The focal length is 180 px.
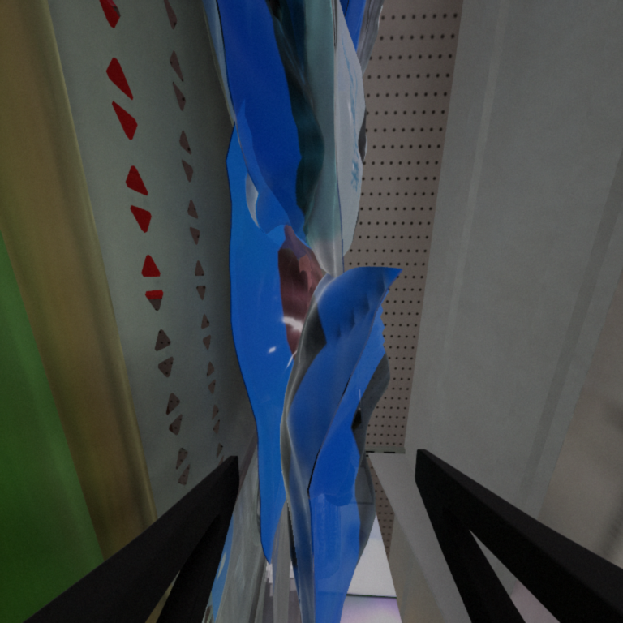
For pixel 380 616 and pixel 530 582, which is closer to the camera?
pixel 530 582

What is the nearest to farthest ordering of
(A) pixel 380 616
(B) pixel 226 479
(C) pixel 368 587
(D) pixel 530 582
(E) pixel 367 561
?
(D) pixel 530 582 → (B) pixel 226 479 → (A) pixel 380 616 → (C) pixel 368 587 → (E) pixel 367 561

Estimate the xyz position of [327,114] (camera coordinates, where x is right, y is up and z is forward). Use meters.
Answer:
(0.009, 0.108, 0.101)

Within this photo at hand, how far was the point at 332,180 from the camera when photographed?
0.338 feet

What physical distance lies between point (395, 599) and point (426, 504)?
415mm

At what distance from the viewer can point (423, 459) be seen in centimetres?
6.5

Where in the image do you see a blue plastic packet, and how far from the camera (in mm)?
(326, 373), 61 mm

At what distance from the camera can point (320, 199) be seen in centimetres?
12.5

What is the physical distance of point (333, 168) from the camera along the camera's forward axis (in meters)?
0.10

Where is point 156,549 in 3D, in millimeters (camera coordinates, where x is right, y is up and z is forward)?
(-30, -46, 35)

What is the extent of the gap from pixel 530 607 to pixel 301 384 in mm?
379

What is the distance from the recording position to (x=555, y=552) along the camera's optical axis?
0.106 feet

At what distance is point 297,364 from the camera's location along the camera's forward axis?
0.10 m

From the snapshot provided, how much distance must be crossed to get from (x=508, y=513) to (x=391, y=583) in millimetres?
455

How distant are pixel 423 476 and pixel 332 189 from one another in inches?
5.36

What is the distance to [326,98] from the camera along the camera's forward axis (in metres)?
0.10

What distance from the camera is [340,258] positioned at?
7.8cm

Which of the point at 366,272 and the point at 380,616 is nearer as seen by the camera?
the point at 366,272
